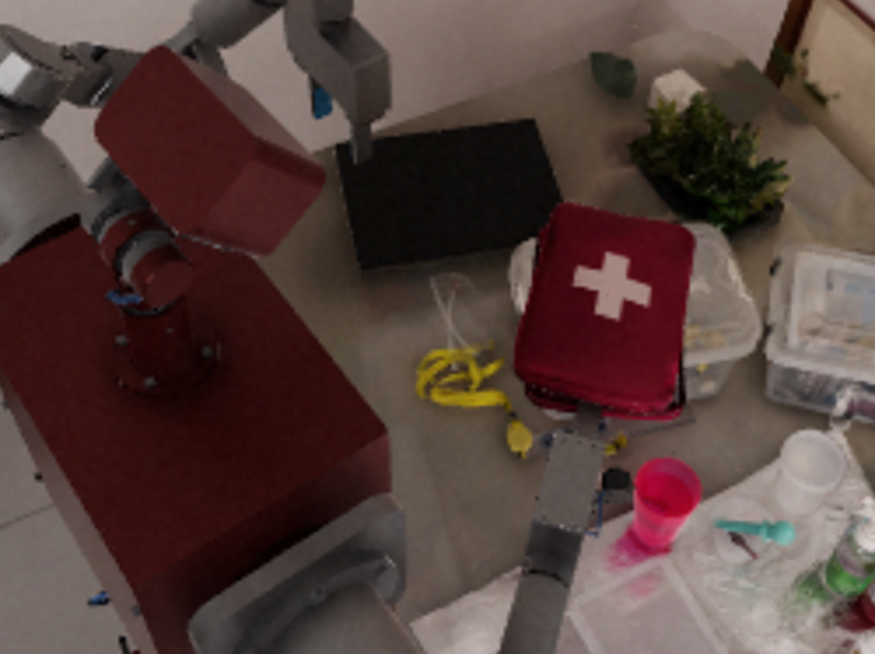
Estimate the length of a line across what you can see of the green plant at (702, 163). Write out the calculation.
True size: about 19.9 cm
Endpoints: (644, 134), (783, 204)
Size in the image = sqrt((783 - 644)^2 + (204 - 134)^2) = 156 px
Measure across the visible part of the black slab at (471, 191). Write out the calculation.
True size: about 26.7 cm
Endpoints: (346, 211), (556, 179)
Size in the image = sqrt((556 - 346)^2 + (211 - 179)^2) = 212 px
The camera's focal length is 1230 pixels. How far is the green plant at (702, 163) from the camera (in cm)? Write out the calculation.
Depth = focal length * true size / size in the image = 1230 * 19.9 / 156 = 156.9 cm
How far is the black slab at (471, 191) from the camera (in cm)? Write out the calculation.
Depth = focal length * true size / size in the image = 1230 * 26.7 / 212 = 154.9 cm
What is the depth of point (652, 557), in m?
1.249
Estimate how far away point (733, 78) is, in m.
1.740
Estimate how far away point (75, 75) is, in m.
1.056
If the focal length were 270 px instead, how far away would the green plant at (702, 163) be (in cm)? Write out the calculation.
Depth = focal length * true size / size in the image = 270 * 19.9 / 156 = 34.4 cm
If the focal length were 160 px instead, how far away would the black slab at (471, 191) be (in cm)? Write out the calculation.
Depth = focal length * true size / size in the image = 160 * 26.7 / 212 = 20.2 cm
